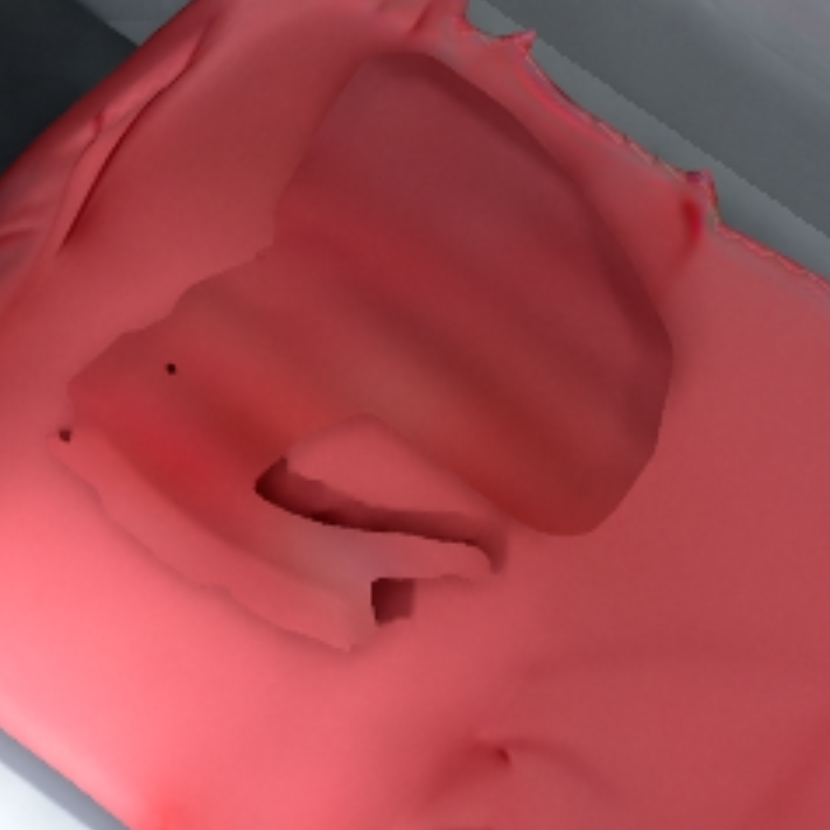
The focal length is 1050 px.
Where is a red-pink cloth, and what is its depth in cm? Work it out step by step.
Pixel: (502, 285)
Edges: (249, 259), (548, 535)
Size in pixels = sqrt((548 - 249)^2 + (535 - 259)^2) = 407 px
Real size: about 18.0 cm
Depth = focal length * real size / size in pixels = 1050 * 18.0 / 407 = 46.4 cm
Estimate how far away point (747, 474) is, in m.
0.484
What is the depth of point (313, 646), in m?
0.458
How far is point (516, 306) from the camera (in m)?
0.477
